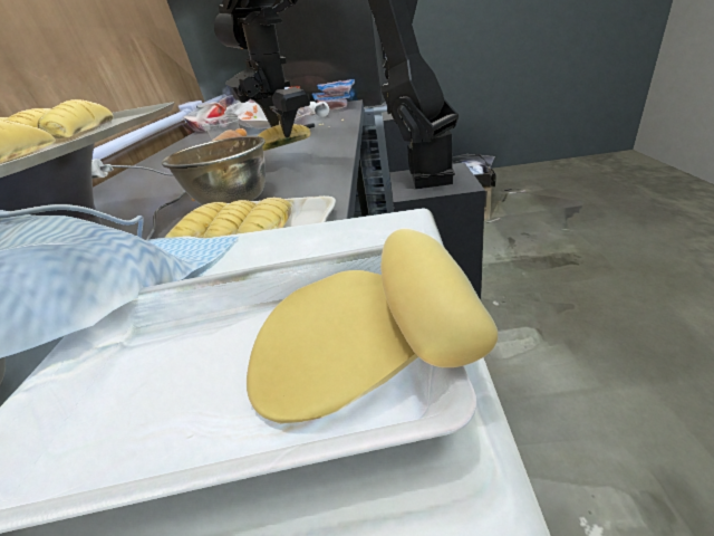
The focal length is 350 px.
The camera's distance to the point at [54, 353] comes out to 21.6 cm.
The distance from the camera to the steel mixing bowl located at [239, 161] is 55.9 cm.
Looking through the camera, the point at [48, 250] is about 23.5 cm away.
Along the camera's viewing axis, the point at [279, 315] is 23.6 cm out.
